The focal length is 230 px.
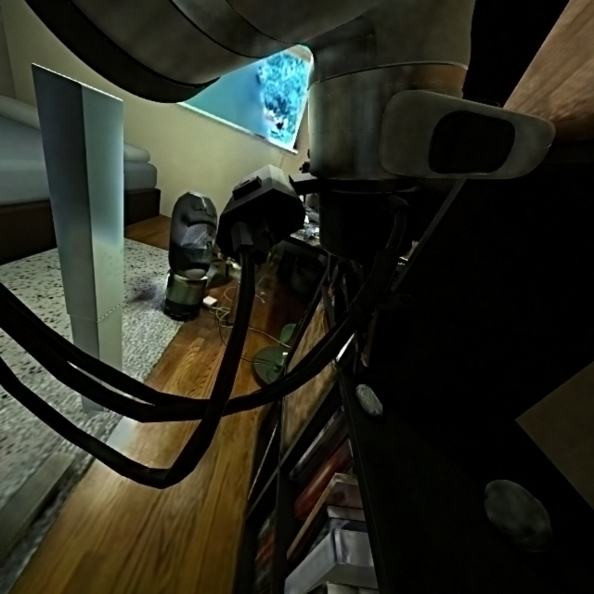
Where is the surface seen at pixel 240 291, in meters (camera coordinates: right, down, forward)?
(-0.017, -0.002, 0.068)

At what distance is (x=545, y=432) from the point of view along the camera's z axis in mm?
429

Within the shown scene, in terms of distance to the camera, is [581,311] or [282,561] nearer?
[581,311]

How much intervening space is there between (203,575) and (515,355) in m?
0.948

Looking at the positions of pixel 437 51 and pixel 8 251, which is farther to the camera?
pixel 8 251

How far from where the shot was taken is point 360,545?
321 mm

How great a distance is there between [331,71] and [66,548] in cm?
108.7

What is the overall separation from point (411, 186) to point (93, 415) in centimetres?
109.9

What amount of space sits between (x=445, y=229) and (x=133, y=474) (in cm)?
34.4

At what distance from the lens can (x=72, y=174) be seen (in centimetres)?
43.9

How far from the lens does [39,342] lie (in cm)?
6.4

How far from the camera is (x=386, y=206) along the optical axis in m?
0.136

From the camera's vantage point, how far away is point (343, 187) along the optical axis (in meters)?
0.149

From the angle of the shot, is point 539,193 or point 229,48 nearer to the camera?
point 229,48

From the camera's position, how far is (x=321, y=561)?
325 millimetres

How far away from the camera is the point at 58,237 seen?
1.630ft

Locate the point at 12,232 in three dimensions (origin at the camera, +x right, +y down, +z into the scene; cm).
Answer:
(-158.9, -36.0, 127.3)
